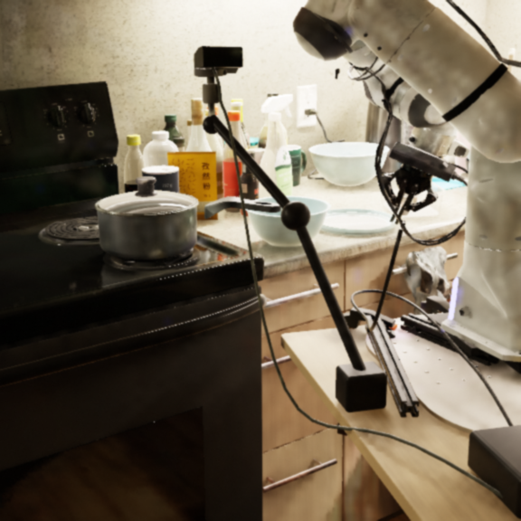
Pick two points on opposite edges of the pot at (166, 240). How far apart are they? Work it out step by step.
Physical size ≈ 18.1 cm
Opposite edges: (99, 236), (197, 231)
Apparent size = √((197 − 99)² + (236 − 231)²) = 98 px
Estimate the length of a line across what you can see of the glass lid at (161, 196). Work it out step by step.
Physical size ≈ 16.6 cm
Opposite edges: (108, 196), (193, 196)
Apparent size = 193 − 108 = 85 px
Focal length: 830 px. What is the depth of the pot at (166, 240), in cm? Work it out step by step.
Distance from the camera = focal length × physical size / apparent size = 830 × 18.1 / 98 = 153.3 cm
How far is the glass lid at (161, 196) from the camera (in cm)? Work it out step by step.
Distance from the camera = focal length × physical size / apparent size = 830 × 16.6 / 85 = 162.1 cm
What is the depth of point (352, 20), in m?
1.28
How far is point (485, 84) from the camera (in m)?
1.19
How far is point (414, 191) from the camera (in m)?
1.81
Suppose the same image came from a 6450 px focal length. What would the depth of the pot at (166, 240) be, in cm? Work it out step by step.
Distance from the camera = focal length × physical size / apparent size = 6450 × 18.1 / 98 = 1191.3 cm
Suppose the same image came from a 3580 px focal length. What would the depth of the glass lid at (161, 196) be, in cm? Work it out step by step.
Distance from the camera = focal length × physical size / apparent size = 3580 × 16.6 / 85 = 699.2 cm
